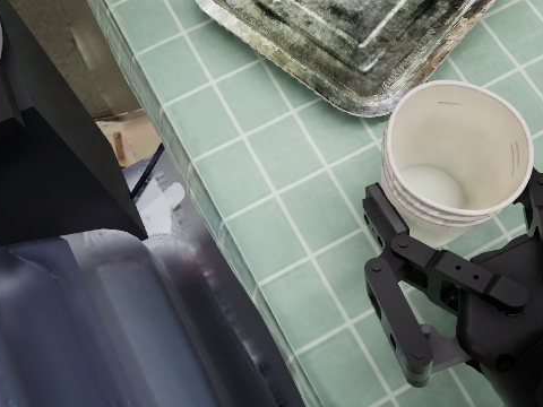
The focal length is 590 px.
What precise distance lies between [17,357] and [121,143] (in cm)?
88.0

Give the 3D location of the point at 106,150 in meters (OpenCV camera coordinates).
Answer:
(-0.194, -0.062, 0.706)

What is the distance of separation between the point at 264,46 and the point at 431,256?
19.6cm

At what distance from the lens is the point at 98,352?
511 millimetres

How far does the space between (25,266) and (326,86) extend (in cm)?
27.2

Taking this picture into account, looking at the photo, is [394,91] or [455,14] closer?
[394,91]

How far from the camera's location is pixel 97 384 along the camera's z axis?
48.6 centimetres

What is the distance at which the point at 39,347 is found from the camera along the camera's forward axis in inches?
16.04

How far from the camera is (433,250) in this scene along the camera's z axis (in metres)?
0.286

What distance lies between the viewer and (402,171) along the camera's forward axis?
36.9cm

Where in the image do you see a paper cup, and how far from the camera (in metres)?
(427, 137), 0.335 metres

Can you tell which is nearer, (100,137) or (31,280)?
(31,280)

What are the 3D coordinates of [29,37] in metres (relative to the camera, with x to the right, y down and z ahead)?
(-0.214, -0.147, 0.532)

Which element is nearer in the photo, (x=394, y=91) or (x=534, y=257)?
(x=534, y=257)

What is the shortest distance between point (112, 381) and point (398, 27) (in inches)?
14.39

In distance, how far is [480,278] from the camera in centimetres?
26.7

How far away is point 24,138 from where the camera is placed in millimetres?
450

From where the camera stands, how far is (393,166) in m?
0.281
